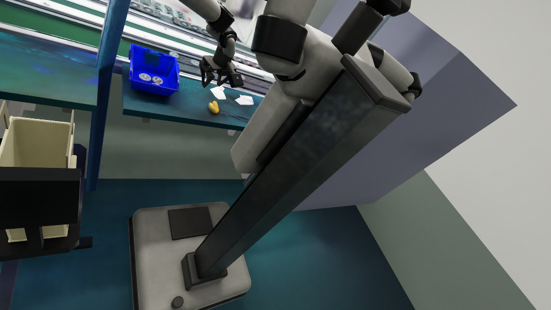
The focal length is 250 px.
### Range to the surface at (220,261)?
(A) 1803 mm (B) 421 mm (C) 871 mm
C

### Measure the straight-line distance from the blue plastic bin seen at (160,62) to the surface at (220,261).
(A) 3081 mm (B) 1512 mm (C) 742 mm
C

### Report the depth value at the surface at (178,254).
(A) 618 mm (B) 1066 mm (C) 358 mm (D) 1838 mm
B

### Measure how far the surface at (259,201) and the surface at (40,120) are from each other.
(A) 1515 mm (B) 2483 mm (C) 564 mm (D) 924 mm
C

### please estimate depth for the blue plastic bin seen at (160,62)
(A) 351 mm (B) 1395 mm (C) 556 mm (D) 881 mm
D

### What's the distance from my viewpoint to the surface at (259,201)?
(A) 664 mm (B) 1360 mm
A

